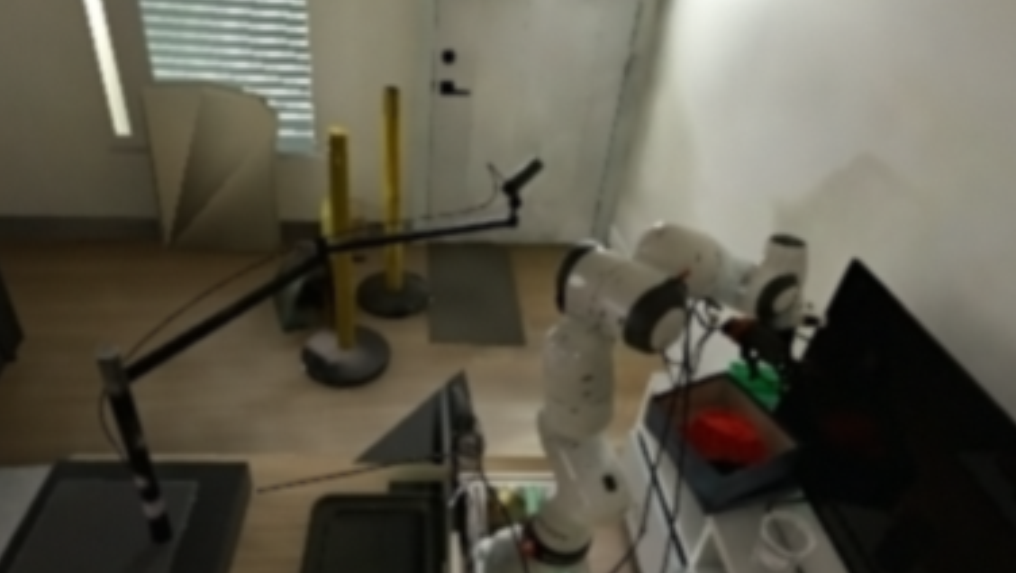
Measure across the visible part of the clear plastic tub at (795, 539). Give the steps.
Physical size ≈ 15.7 cm
Edge pixels: (755, 569), (800, 519)
Apparent size = sqrt((800 - 755)^2 + (569 - 519)^2) = 67 px
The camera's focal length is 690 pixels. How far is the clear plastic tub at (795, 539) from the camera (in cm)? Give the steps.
Distance from the camera = focal length * physical size / apparent size = 690 * 15.7 / 67 = 161.7 cm
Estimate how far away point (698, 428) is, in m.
1.814
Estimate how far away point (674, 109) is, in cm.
308.1
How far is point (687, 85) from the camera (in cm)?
294.5
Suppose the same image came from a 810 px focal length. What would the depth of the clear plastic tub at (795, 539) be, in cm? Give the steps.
Distance from the camera = focal length * physical size / apparent size = 810 * 15.7 / 67 = 189.8 cm
